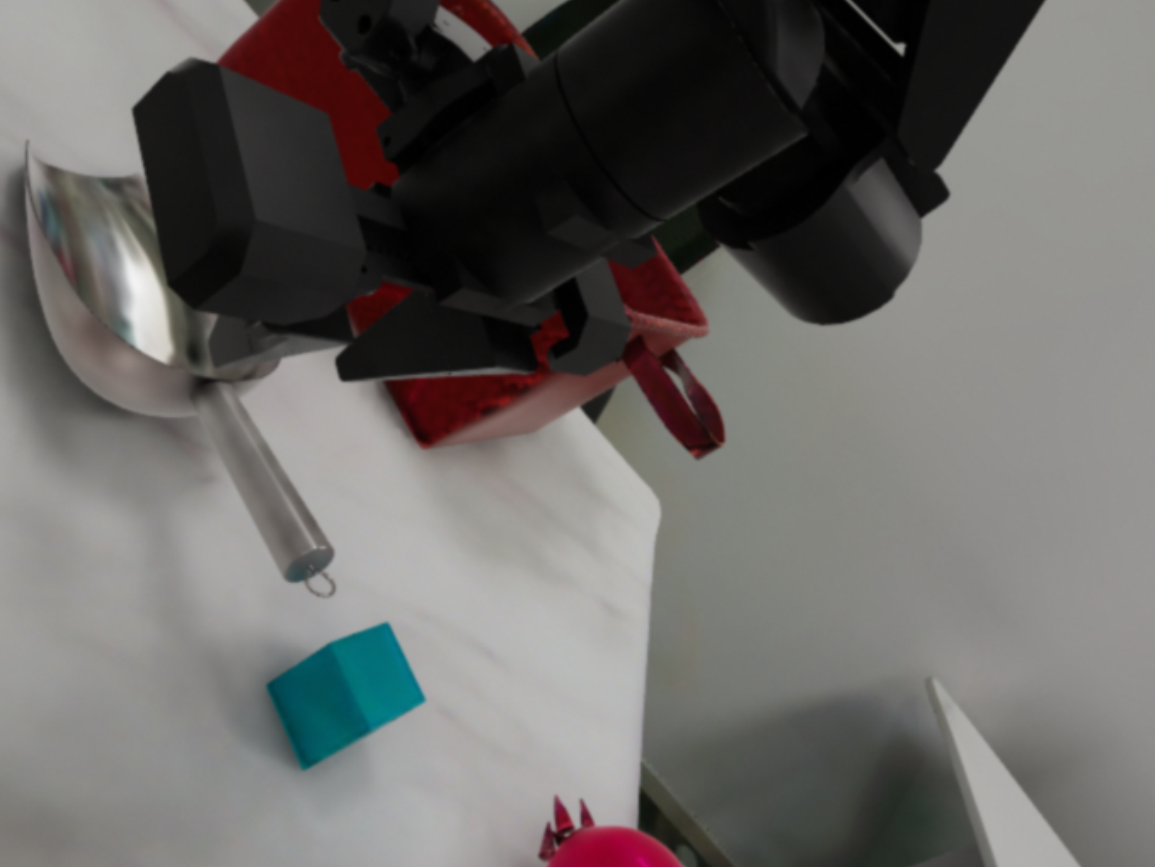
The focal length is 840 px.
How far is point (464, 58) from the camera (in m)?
0.249
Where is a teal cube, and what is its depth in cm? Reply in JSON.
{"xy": [329, 700], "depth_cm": 34.5}
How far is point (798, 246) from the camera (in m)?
0.252
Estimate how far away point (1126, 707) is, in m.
1.694
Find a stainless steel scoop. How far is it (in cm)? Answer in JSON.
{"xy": [82, 273], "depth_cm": 40.3}
